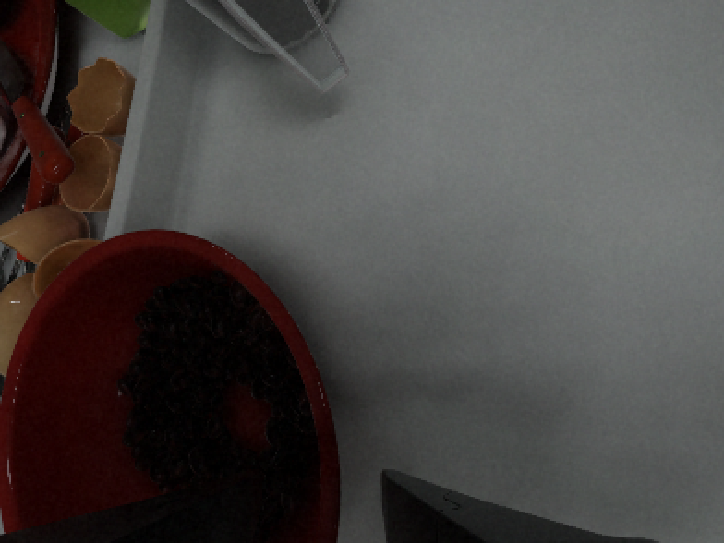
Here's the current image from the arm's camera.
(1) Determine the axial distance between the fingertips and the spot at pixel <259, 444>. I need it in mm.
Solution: It's 66mm.
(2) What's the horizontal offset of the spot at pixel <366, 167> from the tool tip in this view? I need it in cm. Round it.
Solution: Maybe 2cm right.
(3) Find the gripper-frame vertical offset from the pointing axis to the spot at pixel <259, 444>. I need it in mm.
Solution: Move the gripper 18mm down.
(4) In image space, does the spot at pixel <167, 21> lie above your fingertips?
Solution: Yes.
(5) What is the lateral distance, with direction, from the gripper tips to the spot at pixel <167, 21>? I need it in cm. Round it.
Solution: 9cm left, roughly.
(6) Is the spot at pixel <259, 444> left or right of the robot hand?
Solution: Left, as far as I can tell.
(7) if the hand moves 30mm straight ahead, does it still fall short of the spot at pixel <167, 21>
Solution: yes
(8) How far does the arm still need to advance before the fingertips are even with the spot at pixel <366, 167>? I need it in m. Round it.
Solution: 0.05m more.
